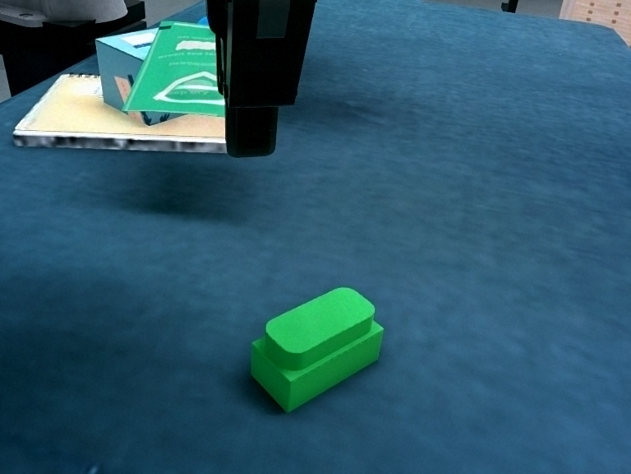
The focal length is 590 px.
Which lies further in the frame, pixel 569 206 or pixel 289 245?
pixel 569 206

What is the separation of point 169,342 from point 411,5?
0.944 meters

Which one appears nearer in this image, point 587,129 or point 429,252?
point 429,252

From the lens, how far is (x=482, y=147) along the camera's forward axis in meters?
0.580

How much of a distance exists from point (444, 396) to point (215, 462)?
0.122m

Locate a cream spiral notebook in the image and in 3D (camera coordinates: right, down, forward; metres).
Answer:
(61, 106), at (-0.238, -0.122, 0.553)

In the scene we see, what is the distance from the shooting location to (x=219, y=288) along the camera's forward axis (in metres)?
0.368

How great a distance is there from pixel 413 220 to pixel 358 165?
9.5 cm

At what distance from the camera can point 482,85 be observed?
2.419 ft

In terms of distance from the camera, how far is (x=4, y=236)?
39.5 cm

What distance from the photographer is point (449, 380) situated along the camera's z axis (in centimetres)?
31.9

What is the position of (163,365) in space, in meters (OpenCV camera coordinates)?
(-0.080, 0.068, 0.311)

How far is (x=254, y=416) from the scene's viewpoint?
28.9 centimetres

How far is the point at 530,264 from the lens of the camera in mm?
417

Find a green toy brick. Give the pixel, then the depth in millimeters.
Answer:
(297, 344), 283 millimeters

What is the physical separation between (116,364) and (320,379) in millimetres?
108

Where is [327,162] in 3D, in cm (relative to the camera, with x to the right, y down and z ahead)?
(1.1, -6.6, 52.6)

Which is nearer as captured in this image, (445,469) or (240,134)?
(240,134)

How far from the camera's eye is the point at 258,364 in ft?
0.984
